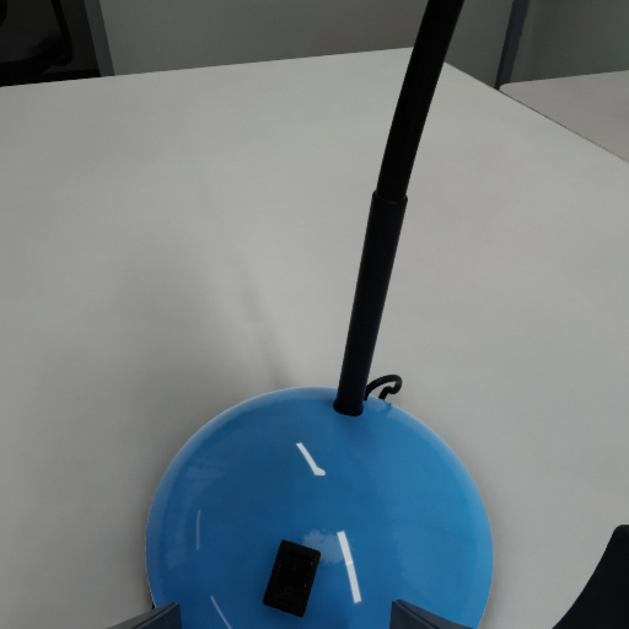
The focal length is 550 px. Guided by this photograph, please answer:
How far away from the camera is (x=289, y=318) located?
1.136 ft

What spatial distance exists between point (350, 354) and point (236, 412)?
6.7 centimetres

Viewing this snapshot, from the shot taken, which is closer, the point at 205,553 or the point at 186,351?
the point at 205,553

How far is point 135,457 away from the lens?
0.266 m

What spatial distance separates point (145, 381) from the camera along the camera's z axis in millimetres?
304

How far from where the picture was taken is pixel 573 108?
25.14 inches

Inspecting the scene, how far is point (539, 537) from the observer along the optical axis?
23.6cm

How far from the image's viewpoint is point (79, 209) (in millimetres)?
451

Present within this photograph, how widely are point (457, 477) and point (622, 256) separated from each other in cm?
26.3

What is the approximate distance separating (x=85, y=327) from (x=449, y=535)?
9.63 inches

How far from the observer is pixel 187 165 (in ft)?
1.695

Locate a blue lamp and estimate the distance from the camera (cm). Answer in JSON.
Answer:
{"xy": [242, 503], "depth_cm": 20.5}

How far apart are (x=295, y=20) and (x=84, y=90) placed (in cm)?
70.4

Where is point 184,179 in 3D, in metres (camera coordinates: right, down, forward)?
(-0.117, -0.121, 0.493)

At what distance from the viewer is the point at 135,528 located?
238 millimetres

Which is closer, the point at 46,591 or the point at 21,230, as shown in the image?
the point at 46,591

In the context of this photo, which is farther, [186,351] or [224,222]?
[224,222]

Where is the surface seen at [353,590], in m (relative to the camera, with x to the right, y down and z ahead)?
(0.013, 0.094, 0.186)
